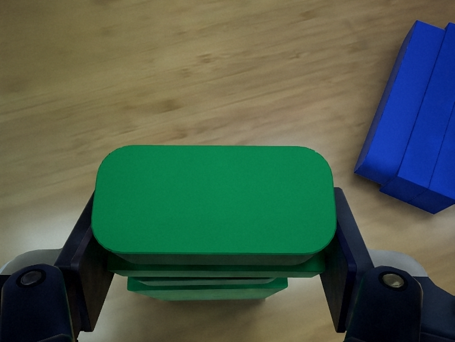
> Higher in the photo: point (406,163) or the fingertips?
point (406,163)
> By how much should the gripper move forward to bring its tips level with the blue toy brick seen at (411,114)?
5.2 in
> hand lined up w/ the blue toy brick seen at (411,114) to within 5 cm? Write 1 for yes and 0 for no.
0
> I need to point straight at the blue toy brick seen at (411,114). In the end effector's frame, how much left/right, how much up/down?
right 4.8 in, then down 0.4 in
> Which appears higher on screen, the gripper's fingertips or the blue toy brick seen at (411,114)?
the blue toy brick seen at (411,114)
